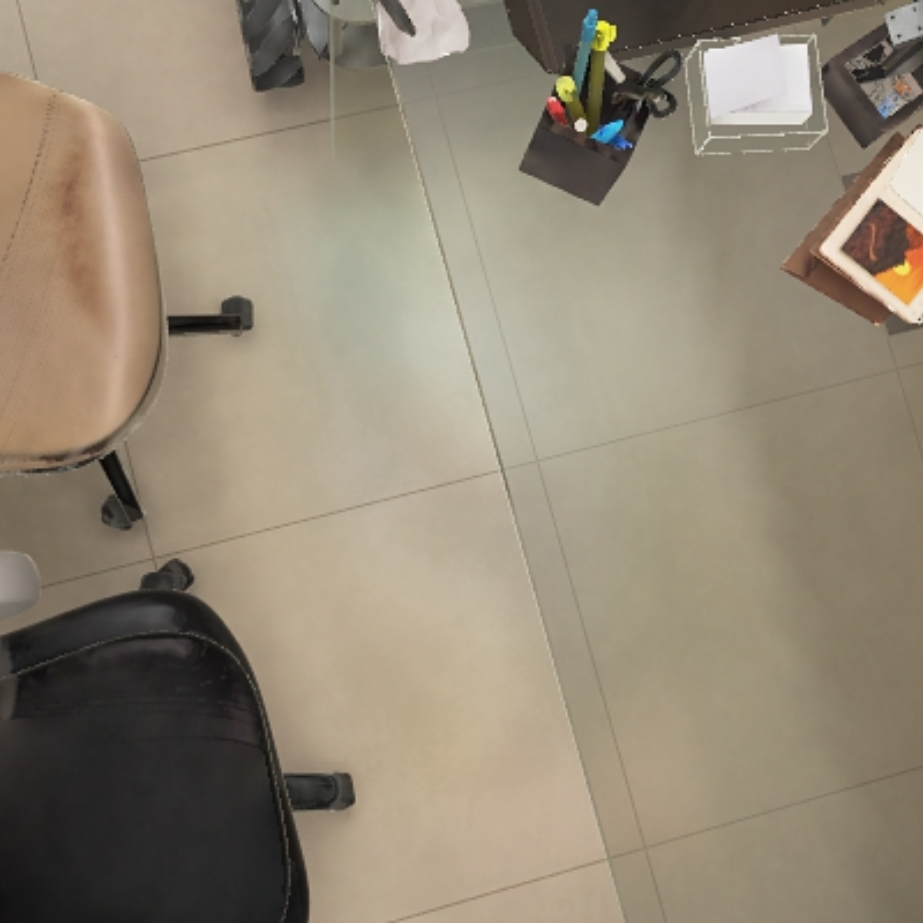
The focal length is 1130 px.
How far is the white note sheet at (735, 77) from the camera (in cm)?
98.7
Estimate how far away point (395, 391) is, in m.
1.732
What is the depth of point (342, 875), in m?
1.646
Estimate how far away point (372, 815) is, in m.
1.659
